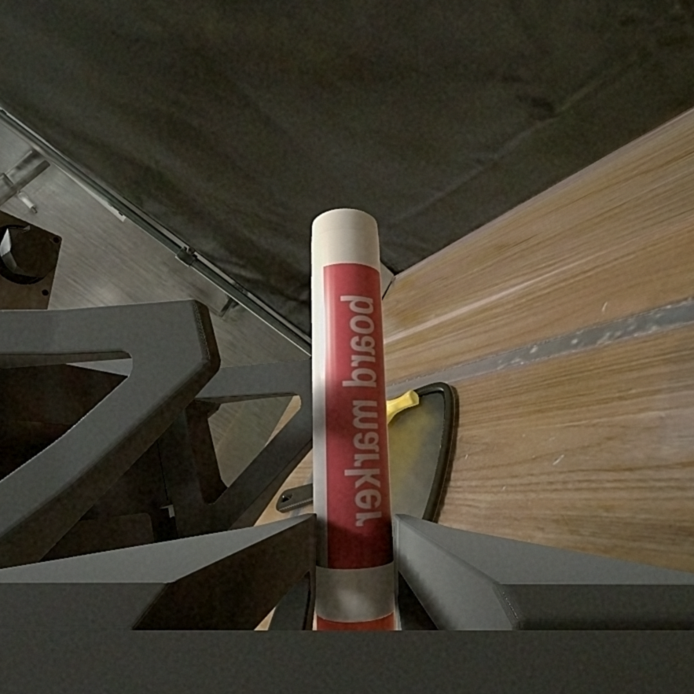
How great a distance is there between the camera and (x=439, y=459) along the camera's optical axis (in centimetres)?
37.2

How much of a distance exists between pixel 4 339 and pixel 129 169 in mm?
868

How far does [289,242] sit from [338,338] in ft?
2.483

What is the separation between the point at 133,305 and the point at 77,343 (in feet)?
0.043

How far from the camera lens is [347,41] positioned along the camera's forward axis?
51.4 cm

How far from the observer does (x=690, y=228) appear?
0.333m

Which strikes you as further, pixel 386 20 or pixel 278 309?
pixel 278 309

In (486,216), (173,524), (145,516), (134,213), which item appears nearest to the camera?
(145,516)

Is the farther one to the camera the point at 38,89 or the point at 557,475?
the point at 38,89

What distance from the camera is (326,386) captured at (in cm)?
10.7

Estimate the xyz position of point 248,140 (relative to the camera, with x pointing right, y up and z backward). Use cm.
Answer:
(-14.1, 29.8, -67.9)

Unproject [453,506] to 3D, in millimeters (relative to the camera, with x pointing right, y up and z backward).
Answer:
(80, -120, -341)

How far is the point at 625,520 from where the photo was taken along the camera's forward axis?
0.237 meters

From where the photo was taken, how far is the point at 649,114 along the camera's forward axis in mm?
449

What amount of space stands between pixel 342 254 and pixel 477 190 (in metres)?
0.538

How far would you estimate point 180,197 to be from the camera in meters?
0.855

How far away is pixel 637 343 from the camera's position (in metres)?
0.304
